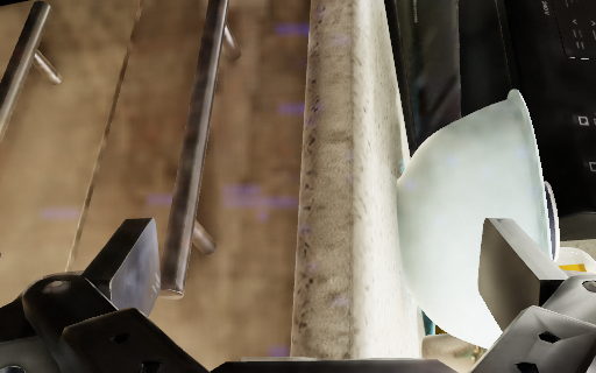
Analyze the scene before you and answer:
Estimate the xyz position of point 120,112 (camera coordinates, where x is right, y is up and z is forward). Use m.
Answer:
(-0.111, 0.046, 0.351)

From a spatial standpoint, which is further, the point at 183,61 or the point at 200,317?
the point at 183,61

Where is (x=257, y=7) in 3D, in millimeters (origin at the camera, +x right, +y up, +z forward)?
(-27, 118, 369)

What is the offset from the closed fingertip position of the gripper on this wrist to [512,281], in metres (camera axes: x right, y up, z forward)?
(0.043, -0.007, -0.036)

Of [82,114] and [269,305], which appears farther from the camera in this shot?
[82,114]

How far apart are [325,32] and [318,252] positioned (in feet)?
0.403

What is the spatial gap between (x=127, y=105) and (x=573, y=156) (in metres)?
0.601

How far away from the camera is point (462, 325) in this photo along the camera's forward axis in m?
0.340

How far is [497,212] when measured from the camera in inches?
12.05

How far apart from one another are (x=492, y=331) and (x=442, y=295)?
0.035 meters

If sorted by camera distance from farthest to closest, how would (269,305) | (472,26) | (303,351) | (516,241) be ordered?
(472,26)
(269,305)
(303,351)
(516,241)

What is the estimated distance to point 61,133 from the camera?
0.355 metres

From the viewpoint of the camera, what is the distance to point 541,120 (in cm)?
77.9

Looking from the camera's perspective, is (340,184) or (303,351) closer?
(303,351)

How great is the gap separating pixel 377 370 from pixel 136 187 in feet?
0.840

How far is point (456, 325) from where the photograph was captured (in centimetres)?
34.4

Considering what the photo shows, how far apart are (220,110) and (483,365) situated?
275 millimetres

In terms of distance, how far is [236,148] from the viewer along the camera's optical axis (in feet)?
1.023

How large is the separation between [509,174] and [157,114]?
20.8 cm

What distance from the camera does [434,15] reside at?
0.434m

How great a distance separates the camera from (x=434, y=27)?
1.456 ft

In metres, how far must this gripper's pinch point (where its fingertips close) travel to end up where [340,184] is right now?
0.078

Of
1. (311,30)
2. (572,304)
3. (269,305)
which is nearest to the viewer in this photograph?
(572,304)

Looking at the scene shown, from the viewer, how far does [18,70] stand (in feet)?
1.118

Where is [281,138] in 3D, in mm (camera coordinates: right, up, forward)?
(-9, 27, 308)

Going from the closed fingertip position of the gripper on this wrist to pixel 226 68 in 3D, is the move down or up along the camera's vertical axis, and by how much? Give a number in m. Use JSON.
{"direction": "up", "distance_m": 0.087}

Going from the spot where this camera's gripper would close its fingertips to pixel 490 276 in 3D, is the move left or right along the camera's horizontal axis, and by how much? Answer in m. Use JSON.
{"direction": "right", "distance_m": 0.043}
